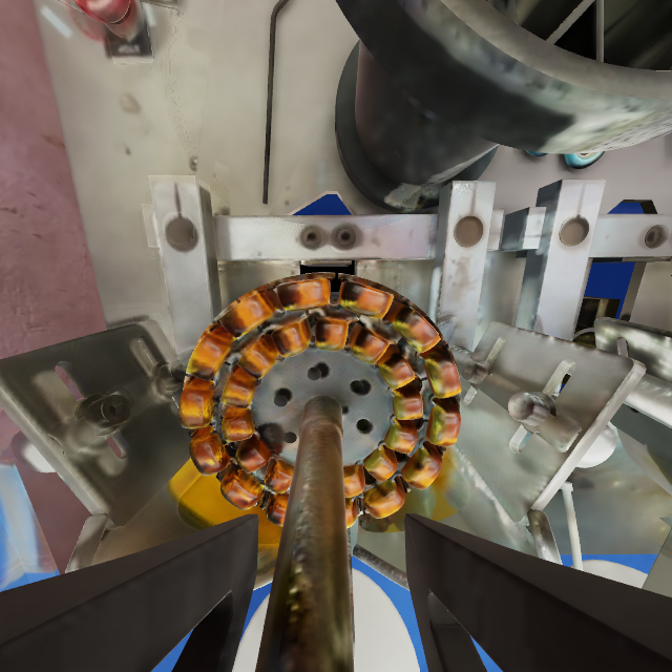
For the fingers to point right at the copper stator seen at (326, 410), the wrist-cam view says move up.
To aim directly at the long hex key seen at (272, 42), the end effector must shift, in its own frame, up.
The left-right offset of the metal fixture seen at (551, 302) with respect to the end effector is 0.161 m right.
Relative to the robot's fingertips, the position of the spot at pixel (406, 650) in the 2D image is lower.
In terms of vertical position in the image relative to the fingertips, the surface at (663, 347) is further up.
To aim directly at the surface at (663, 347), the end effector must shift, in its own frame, up.
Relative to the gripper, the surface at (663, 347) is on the right.
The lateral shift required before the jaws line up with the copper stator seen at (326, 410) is 0.003 m left.
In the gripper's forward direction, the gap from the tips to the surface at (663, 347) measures 0.052 m.
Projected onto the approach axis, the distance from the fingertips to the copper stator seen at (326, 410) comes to 0.042 m.
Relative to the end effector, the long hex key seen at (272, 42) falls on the left.
